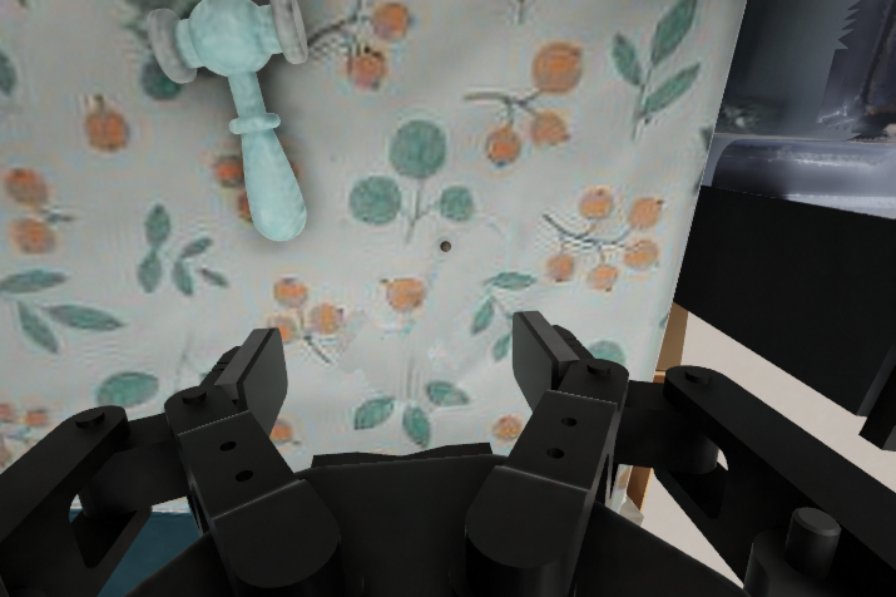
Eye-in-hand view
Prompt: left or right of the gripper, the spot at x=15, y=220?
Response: Left, judging by the image.

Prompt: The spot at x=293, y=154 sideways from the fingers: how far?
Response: Maybe 5.9 cm left.

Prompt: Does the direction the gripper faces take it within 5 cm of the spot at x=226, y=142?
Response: No

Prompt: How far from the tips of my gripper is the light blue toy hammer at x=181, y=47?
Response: Around 20.1 cm, I'd say.

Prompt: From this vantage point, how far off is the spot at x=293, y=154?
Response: Looks like 29.1 cm.

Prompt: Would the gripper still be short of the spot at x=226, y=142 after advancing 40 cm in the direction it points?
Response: No

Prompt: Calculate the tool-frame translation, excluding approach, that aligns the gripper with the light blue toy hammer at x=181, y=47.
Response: Move 10.5 cm left and 10.3 cm up.

